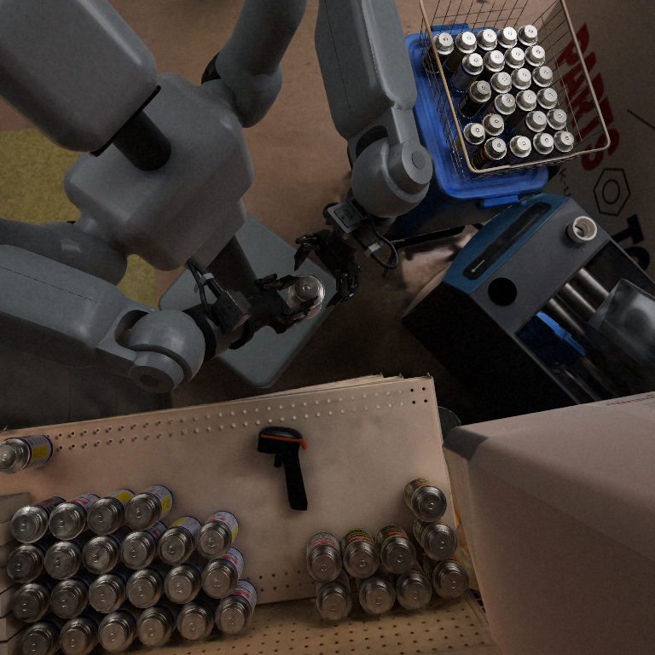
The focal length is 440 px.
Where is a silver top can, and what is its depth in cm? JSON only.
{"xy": [23, 522], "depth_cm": 80.5}
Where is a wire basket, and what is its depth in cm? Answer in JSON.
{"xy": [422, 9], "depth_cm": 122.4}
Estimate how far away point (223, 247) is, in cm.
110.0
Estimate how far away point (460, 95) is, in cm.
140.5
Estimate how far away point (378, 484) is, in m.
0.92
